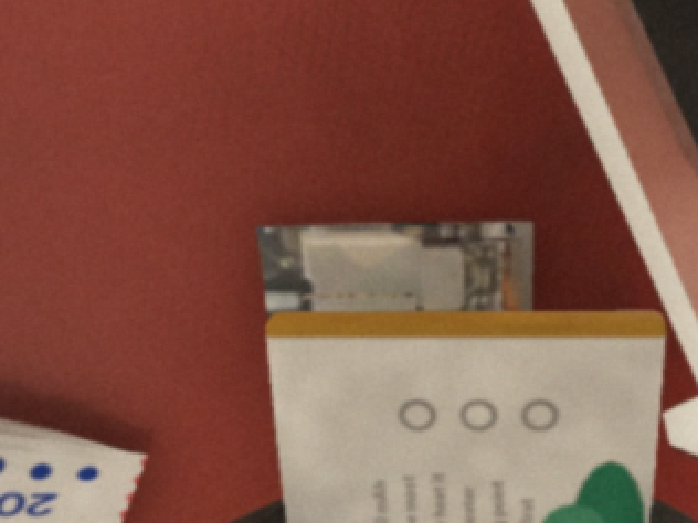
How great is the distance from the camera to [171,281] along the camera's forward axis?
0.574 feet

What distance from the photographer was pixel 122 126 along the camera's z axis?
0.161m

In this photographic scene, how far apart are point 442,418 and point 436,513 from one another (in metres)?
0.020

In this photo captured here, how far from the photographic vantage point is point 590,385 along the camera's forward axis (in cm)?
12.8

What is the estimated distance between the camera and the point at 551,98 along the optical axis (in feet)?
0.473

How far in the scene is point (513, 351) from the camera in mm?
127

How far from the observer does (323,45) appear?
0.147 metres

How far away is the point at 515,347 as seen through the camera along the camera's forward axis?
12.7 centimetres

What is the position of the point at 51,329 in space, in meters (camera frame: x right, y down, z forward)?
(-0.059, 0.013, 0.185)

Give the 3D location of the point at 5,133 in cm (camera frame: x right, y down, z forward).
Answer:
(-6.3, -2.6, 16.5)

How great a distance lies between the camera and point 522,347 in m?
0.127

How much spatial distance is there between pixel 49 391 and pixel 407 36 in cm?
11.0

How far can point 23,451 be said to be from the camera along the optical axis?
0.184 m

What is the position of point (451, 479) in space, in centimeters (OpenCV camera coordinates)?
(1.8, 3.6, 14.1)
